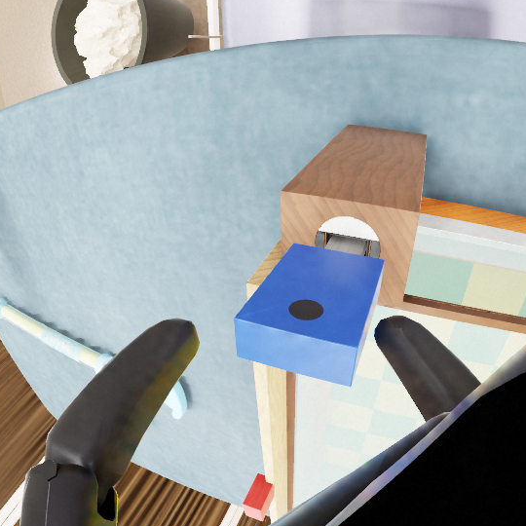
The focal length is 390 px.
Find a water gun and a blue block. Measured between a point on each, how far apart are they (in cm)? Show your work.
Water gun: at (67, 346), depth ~ 45.9 cm
Blue block: at (286, 324), depth ~ 8.3 cm
Offset across the image ~ 31.4 cm
Depth offset = 45.9 - 8.3 = 37.6 cm
Distance = sqrt(offset across the image**2 + depth offset**2) = sqrt(31.4**2 + 37.6**2) = 49.0 cm
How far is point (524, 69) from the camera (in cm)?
16.0
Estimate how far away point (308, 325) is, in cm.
8.2
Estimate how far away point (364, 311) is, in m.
0.087
